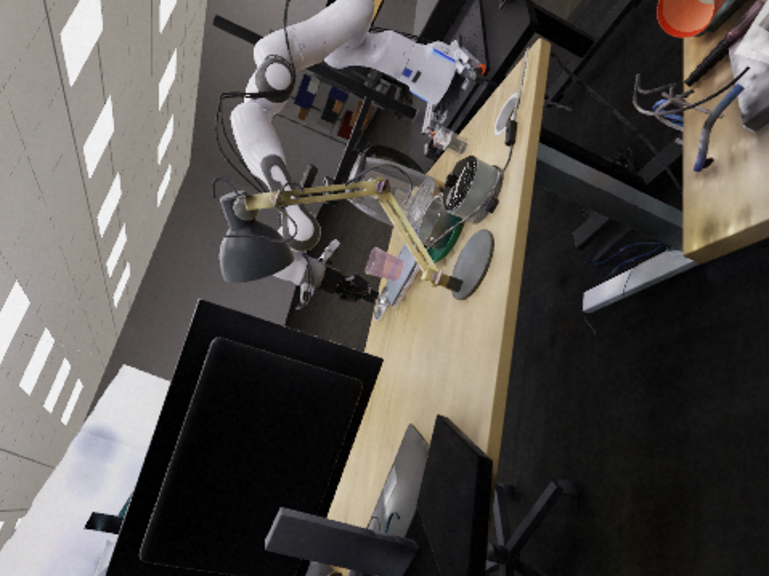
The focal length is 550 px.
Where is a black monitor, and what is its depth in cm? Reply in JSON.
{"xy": [292, 438], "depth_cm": 96.7}
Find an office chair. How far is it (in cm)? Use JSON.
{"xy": [509, 560], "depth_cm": 174.2}
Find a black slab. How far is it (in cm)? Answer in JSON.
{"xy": [459, 531], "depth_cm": 77.6}
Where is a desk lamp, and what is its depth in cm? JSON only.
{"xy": [254, 259], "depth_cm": 103.0}
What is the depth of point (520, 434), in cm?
212.1
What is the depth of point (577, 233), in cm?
206.3
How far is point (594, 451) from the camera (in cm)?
172.1
